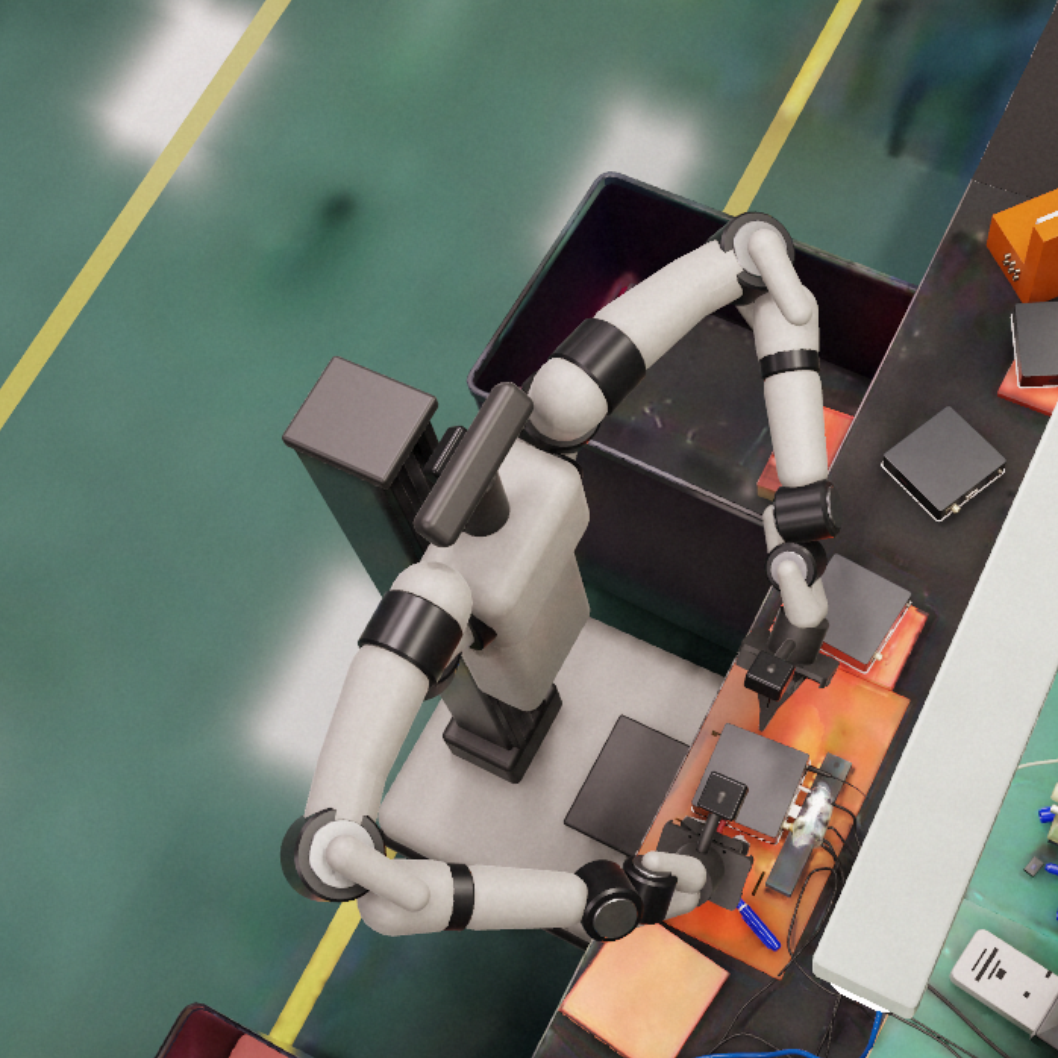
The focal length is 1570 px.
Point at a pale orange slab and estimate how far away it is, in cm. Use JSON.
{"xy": [664, 1007], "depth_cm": 172.5}
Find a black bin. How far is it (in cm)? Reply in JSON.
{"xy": [208, 1042], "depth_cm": 224.6}
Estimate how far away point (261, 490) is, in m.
3.000
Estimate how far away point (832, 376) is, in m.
2.443
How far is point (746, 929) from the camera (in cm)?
175.0
